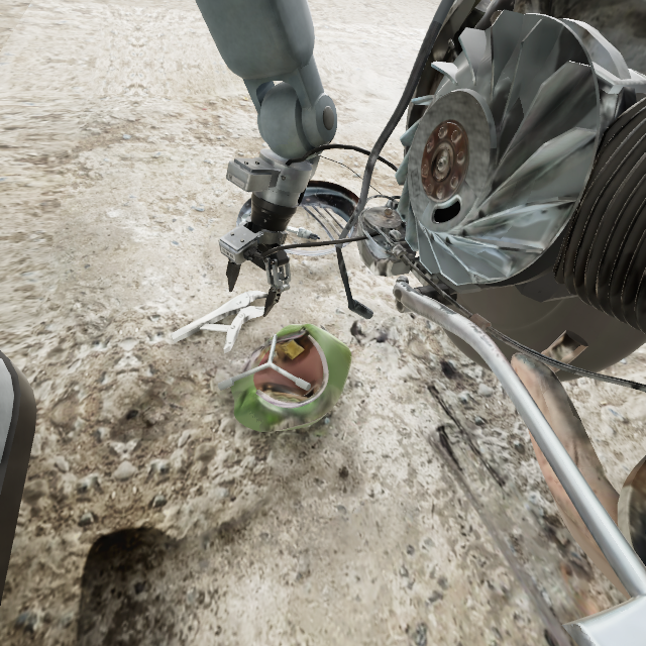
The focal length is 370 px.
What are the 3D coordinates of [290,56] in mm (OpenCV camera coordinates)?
(-35, -283, 397)

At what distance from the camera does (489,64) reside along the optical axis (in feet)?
0.902

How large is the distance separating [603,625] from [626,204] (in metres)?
0.208

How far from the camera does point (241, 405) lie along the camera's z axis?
0.543 meters

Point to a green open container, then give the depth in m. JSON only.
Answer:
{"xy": [322, 367], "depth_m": 0.545}

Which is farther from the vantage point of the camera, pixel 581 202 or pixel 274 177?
pixel 274 177

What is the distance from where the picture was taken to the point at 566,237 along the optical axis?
0.833ft

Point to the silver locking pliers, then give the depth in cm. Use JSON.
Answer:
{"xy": [229, 307], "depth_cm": 65.4}

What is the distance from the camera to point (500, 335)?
0.313m

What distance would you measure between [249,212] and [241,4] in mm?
484

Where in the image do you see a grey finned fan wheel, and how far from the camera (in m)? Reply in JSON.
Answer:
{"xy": [537, 79], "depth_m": 0.250}

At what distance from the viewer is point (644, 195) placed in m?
0.207

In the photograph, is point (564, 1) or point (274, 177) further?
point (274, 177)

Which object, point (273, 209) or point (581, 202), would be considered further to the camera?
point (273, 209)

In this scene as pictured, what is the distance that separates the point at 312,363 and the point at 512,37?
41.7 centimetres

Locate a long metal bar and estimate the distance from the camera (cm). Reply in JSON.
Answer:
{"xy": [629, 627], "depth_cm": 16.3}

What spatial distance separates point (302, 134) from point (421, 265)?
22.0 cm

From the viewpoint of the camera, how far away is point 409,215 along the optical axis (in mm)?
383

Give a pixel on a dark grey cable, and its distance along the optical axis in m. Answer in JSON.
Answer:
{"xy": [407, 92], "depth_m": 0.358}

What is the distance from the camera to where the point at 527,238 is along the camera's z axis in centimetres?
28.0

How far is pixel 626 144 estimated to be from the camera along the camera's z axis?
0.217 m

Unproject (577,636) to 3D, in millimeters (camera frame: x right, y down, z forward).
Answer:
(111, 136, 163)
